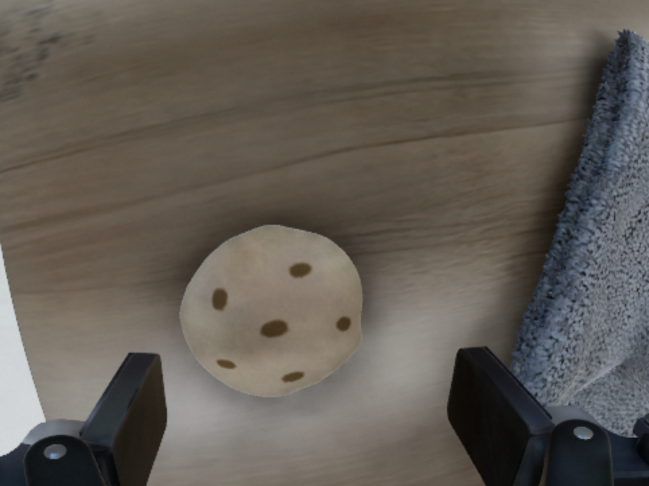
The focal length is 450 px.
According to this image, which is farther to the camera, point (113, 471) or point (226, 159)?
point (226, 159)

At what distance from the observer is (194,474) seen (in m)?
0.149

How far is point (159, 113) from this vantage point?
14.2cm

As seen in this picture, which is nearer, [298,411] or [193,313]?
[193,313]

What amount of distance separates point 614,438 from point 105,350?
6.00 inches

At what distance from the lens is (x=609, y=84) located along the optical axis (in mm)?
155

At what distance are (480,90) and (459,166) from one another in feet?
0.102

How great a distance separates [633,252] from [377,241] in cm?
10.6

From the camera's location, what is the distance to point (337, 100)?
0.492 feet

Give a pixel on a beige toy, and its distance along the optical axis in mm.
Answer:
[257,343], 117 mm

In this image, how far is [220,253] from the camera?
0.403ft

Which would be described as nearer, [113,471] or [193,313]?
[113,471]

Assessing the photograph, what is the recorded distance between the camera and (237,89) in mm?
145

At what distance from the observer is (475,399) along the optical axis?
0.314 ft

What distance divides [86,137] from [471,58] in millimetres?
145

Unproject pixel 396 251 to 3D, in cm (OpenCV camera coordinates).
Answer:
(2.5, 0.3, 15.5)

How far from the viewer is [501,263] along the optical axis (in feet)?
0.529

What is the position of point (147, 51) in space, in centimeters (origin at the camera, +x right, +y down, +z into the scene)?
(-6.1, -6.8, 14.0)
